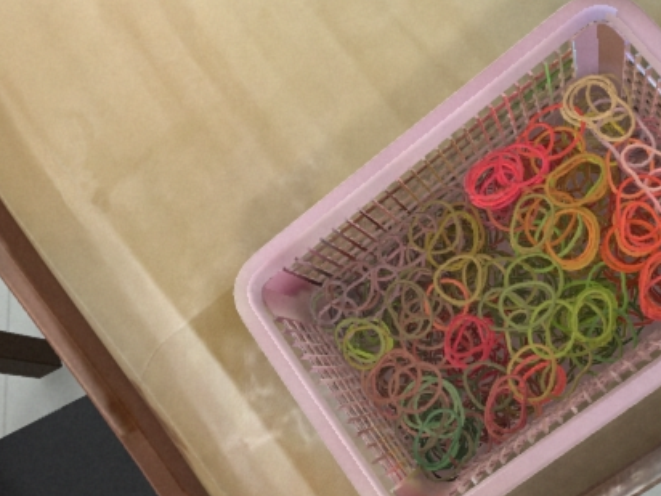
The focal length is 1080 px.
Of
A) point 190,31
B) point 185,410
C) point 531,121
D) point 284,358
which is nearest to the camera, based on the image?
point 284,358

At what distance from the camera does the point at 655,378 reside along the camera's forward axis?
0.479 meters

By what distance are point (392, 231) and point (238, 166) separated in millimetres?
111

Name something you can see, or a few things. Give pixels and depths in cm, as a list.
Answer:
- pink plastic basket (278, 288): 55.7 cm

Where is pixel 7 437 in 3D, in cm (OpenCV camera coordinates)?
(-28.3, 16.5, 92.7)

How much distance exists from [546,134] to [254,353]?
0.645ft

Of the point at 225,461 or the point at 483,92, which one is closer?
the point at 483,92

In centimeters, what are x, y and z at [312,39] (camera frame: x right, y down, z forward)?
(-1.1, -11.9, 63.0)

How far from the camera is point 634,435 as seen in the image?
541 millimetres

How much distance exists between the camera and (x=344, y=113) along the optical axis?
0.616 meters

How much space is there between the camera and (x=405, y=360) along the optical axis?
1.861 ft

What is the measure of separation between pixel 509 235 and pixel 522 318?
0.144 ft

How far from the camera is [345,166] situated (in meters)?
0.610

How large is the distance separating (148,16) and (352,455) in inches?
12.17

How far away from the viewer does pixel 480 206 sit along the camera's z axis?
1.853 ft

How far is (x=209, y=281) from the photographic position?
0.621 m

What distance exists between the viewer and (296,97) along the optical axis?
2.055ft

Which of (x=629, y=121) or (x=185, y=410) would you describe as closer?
(x=629, y=121)
